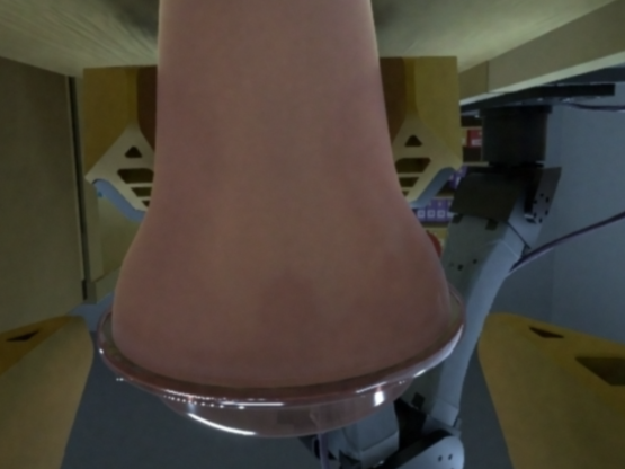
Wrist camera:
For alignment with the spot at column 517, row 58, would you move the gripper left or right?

Going by the photo, right.

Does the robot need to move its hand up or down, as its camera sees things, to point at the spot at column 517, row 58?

Up.

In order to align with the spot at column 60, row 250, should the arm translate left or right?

Left, I think.

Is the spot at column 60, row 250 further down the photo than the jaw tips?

No.

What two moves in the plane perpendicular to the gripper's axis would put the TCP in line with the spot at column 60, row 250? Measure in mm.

It's 134 mm left and 62 mm down.

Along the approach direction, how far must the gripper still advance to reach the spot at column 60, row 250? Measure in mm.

I'd say 116 mm.

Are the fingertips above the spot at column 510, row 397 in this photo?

Yes.

